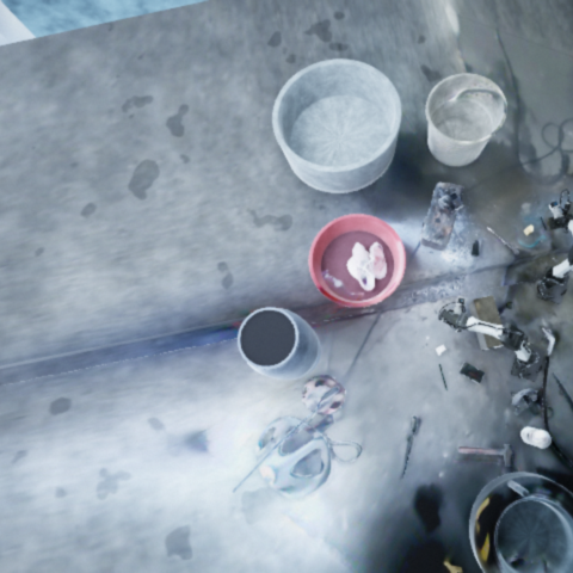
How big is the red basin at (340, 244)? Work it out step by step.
Actual size: about 53.1 cm
Opposite edges: (323, 294), (390, 226)
Size in the image = sqrt((390 - 323)^2 + (294 - 226)^2) = 95 px
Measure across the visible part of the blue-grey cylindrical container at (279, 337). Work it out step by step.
Actual size: about 29.1 cm
Opposite edges: (264, 374), (294, 314)
Size in the image = sqrt((294 - 264)^2 + (374 - 314)^2) = 67 px
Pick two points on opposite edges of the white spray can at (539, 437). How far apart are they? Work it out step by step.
Actual size: about 16.7 cm
Opposite edges: (521, 431), (551, 442)
Size in the image = sqrt((551 - 521)^2 + (442 - 431)^2) = 32 px
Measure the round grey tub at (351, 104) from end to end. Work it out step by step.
Actual size: about 78.2 cm
Opposite edges: (311, 64), (371, 183)
Size in the image = sqrt((371 - 311)^2 + (183 - 64)^2) = 133 px
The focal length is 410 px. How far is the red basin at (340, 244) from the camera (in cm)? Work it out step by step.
Distance = focal length * actual size / size in the image = 410 * 53.1 / 95 = 229.2 cm
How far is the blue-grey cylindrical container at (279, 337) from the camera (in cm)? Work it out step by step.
Distance = focal length * actual size / size in the image = 410 * 29.1 / 67 = 178.1 cm
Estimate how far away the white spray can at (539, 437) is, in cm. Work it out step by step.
Distance = focal length * actual size / size in the image = 410 * 16.7 / 32 = 214.0 cm
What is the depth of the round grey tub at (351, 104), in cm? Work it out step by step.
Distance = focal length * actual size / size in the image = 410 * 78.2 / 133 = 241.1 cm
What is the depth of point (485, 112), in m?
2.47
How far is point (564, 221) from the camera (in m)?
2.12
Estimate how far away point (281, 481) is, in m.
2.16
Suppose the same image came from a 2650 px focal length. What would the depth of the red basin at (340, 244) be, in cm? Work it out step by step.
Distance = focal length * actual size / size in the image = 2650 * 53.1 / 95 = 1481.2 cm
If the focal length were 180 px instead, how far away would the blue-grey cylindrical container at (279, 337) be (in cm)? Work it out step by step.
Distance = focal length * actual size / size in the image = 180 * 29.1 / 67 = 78.2 cm
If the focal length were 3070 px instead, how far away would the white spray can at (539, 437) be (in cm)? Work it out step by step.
Distance = focal length * actual size / size in the image = 3070 * 16.7 / 32 = 1602.2 cm
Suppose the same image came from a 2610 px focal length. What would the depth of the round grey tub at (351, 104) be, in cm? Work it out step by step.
Distance = focal length * actual size / size in the image = 2610 * 78.2 / 133 = 1534.6 cm
